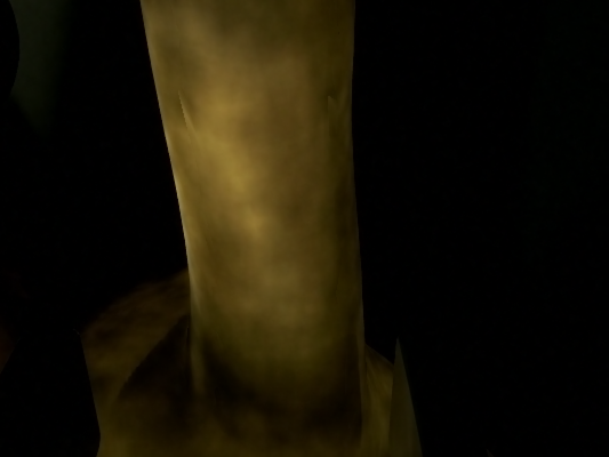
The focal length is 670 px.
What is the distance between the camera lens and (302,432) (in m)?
0.091

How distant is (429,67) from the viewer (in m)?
0.124

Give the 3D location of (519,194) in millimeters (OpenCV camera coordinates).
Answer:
(44, -7, 137)

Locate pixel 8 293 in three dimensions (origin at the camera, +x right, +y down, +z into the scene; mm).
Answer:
(-54, 12, 122)

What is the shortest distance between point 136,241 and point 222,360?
6.0cm

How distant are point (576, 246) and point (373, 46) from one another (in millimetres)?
63

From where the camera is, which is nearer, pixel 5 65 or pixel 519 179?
pixel 5 65

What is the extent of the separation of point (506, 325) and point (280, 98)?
106 millimetres

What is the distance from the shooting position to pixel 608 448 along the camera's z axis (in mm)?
157

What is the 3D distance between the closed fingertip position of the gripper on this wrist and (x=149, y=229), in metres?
0.057

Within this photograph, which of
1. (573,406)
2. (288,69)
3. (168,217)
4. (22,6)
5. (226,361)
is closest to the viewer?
(288,69)

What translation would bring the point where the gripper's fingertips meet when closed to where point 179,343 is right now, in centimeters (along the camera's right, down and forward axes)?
(-1.1, -0.2, 1.3)

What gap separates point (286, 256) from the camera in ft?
0.256

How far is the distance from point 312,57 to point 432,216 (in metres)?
0.079

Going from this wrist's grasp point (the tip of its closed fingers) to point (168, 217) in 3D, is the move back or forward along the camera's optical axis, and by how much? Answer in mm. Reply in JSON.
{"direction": "forward", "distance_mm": 46}

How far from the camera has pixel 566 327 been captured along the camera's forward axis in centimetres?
15.5

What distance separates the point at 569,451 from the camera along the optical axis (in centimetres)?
15.7

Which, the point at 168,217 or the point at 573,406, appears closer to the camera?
the point at 168,217

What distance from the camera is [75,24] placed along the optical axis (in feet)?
0.391

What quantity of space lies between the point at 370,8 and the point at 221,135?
0.196 ft

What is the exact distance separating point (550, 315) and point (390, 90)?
0.218ft

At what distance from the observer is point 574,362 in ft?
0.526

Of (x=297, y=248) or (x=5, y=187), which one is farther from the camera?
(x=5, y=187)

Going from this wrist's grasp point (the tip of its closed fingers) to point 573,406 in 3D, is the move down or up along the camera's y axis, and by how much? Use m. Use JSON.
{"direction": "down", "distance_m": 0.024}

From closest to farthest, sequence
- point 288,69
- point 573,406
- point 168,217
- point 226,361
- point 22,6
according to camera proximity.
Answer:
point 288,69 → point 226,361 → point 22,6 → point 168,217 → point 573,406

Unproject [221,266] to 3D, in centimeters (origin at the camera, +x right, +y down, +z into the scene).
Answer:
(-1.0, 0.5, 8.1)

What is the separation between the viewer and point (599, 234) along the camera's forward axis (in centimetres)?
14.2
